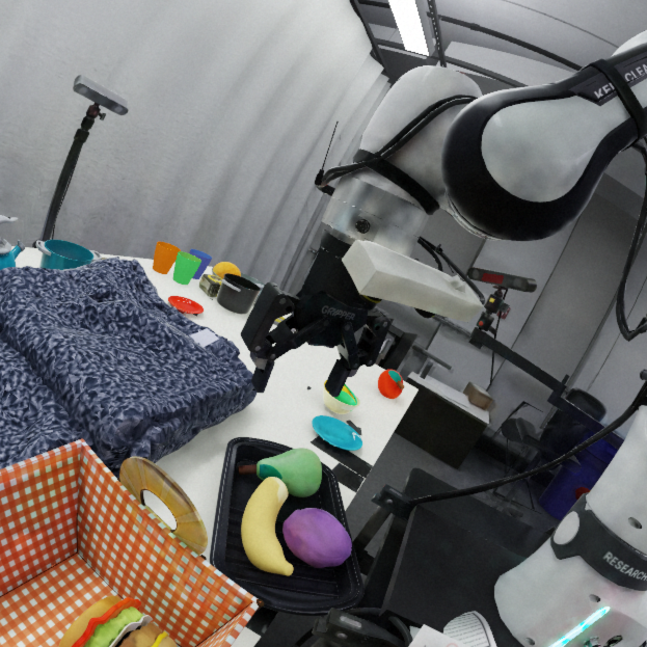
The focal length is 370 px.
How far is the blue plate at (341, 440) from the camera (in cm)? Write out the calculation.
Actual span ≈ 9.9 cm
Edges: (312, 420), (362, 445)
Apparent span = √((362 − 312)² + (445 − 420)²) = 56 px
Depth = focal length × actual span / apparent span = 370 × 9.9 / 56 = 65.4 cm
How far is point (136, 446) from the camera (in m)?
0.287
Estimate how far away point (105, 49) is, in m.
0.694
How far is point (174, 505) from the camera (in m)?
0.186
